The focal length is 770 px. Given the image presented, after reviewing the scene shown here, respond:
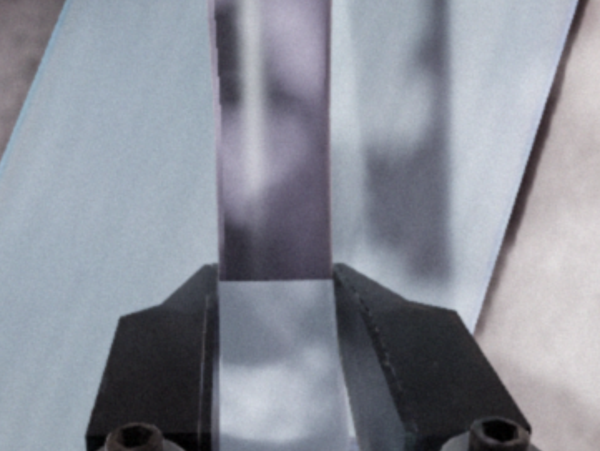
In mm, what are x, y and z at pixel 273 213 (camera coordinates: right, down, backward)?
(-4, -2, -123)

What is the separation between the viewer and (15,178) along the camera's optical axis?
0.202m

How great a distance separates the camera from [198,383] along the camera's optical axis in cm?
8.6

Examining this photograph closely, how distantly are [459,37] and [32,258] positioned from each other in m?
0.131

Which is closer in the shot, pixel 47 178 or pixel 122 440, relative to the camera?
pixel 122 440

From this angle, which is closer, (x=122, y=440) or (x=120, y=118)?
(x=122, y=440)

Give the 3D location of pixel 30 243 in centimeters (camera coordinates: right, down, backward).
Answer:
(-7.2, 0.5, -20.1)

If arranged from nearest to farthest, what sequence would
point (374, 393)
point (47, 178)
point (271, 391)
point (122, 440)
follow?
point (122, 440), point (374, 393), point (271, 391), point (47, 178)

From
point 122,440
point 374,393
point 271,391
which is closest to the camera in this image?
point 122,440

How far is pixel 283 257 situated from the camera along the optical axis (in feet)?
0.404

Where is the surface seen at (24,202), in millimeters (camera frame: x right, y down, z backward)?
(-74, -6, -201)

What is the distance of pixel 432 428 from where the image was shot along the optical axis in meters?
0.079

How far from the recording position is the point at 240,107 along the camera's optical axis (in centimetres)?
12.5

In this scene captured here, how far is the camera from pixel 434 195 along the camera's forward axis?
21.2 centimetres

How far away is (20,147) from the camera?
202 millimetres

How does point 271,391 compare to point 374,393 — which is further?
point 271,391

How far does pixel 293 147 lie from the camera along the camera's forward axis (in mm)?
124

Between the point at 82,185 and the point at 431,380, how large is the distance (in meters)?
0.139

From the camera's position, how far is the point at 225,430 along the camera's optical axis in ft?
0.404

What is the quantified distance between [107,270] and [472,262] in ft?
0.319

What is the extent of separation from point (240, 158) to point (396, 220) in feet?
0.306

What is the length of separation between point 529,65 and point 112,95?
0.376 feet
